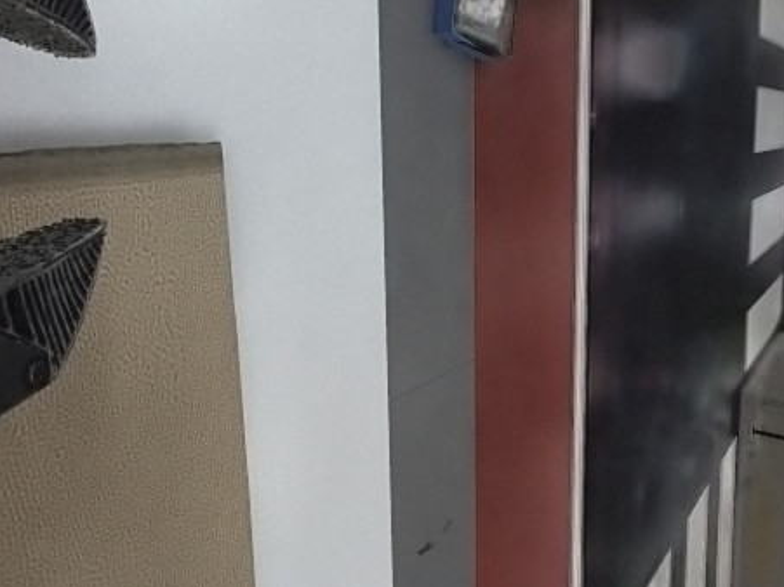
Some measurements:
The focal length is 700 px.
lateral offset of the spot at pixel [350, 417] from the gripper fingers? Answer in a sentence.
=> The TCP must translate sideways to align with the spot at pixel [350, 417], by 2 inches to the right.
For the fingers to point straight at the spot at pixel [254, 369], how much horizontal and vertical travel is needed? Answer in a sentence.
=> The lateral and vertical move bringing the gripper in line with the spot at pixel [254, 369] is 0 inches to the right and 5 inches down.
vertical distance from gripper axis to the spot at pixel [350, 417] (tool frame)? Answer in a sentence.
=> In the wrist camera image, the vertical offset of the spot at pixel [350, 417] from the gripper's pointing line is 7 inches down.
In the gripper's frame, what's the up/down move from the current aim to the spot at pixel [152, 375]? Answer in a sentence.
=> In the gripper's own frame, the spot at pixel [152, 375]'s up/down displacement from the approach line is 4 inches down.
What's the depth of the spot at pixel [350, 417] in this frame? Answer in a sentence.
=> The distance between the lens and the spot at pixel [350, 417] is 17 inches.
By how much should the gripper move forward to bring its tips level with the spot at pixel [254, 369]? Answer in a sentence.
=> The approach-axis offset between the TCP and the spot at pixel [254, 369] is 6 inches.
